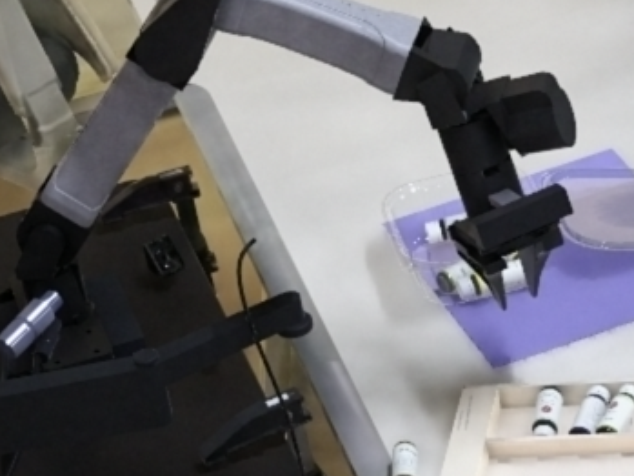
**Question:** I'd like the distance from the camera to the spot at (591, 382).
(a) 18.9 feet
(b) 12.0 feet
**Answer:** b

**Question:** I'd like the distance from the camera to the spot at (171, 451).
(a) 2.7 feet
(b) 5.7 feet
(c) 12.0 feet
(d) 1.3 feet
**Answer:** c

**Question:** I'd like the distance from the camera to the spot at (171, 311).
(a) 24.7 feet
(b) 12.7 feet
**Answer:** b

**Question:** I'd like the distance from the camera to the spot at (633, 151).
(a) 22.4 feet
(b) 13.3 feet
(c) 4.7 feet
(d) 7.9 feet
**Answer:** b

